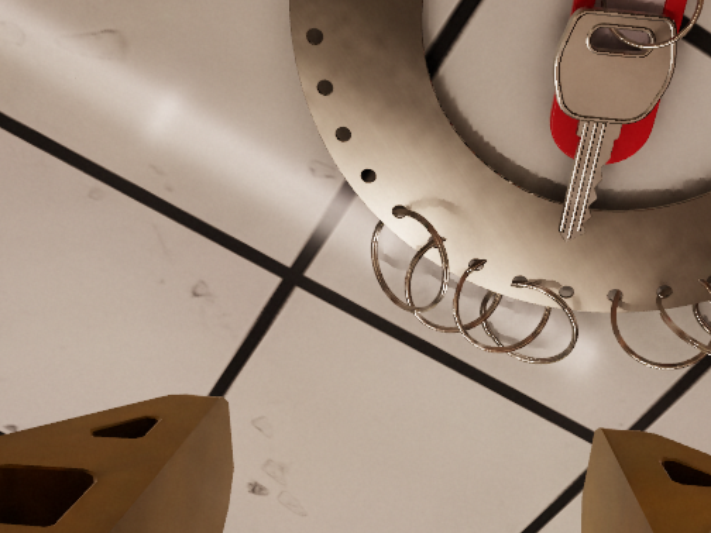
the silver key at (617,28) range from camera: 172 millimetres
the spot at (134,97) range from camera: 202 millimetres
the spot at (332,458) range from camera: 255 millimetres
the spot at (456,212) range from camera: 201 millimetres
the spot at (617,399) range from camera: 230 millimetres
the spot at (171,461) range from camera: 78 millimetres
